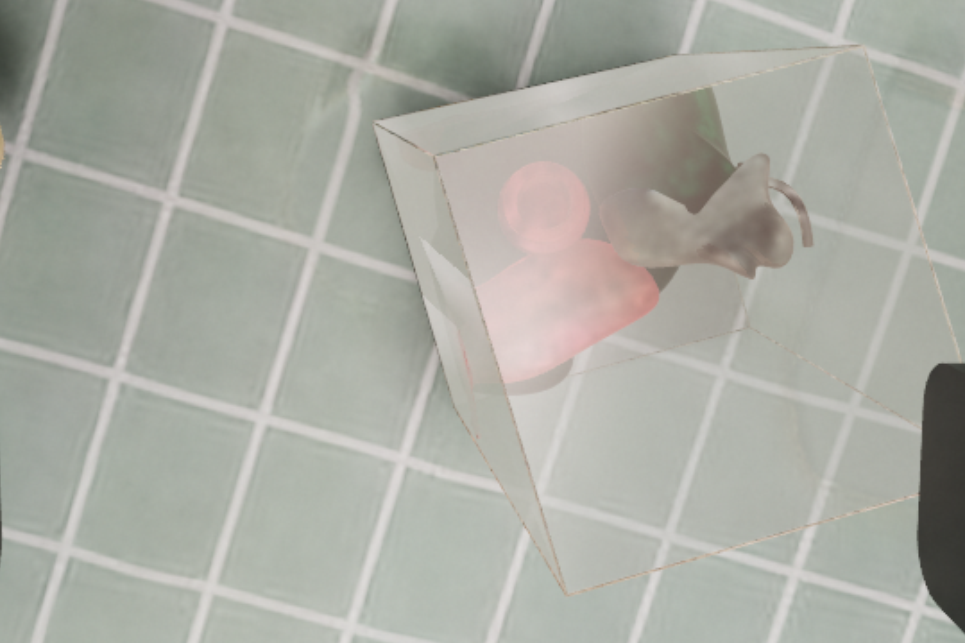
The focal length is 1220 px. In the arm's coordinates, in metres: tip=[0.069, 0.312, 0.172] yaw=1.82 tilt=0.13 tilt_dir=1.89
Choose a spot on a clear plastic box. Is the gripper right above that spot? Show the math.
Clear plastic box: at (595, 258)
Going straight down, the gripper lands at: (342, 225)
Offset right in the picture ~ 0.038 m
Offset up in the picture ~ 0.006 m (measured parallel to the ground, though from here the point appears below the landing spot)
Picture right, in the arm's axes = (cos(yaw), sin(yaw)) = (cos(1.82), sin(1.82)) = (-0.247, 0.969)
Picture up, in the arm's axes = (-sin(yaw), cos(yaw)) = (-0.969, -0.247)
Move = offset right * picture right + offset up * picture up = 0.038 * (-0.247, 0.969) + 0.006 * (-0.969, -0.247) = (-0.015, 0.035) m
Goal = tip + move = (0.069, 0.312) + (-0.015, 0.035) = (0.054, 0.347) m
Distance to move = sqrt((-0.015)**2 + 0.035**2) = 0.038 m
Lined up (within 0.02 m)? 0.038 >= 0.02, so no
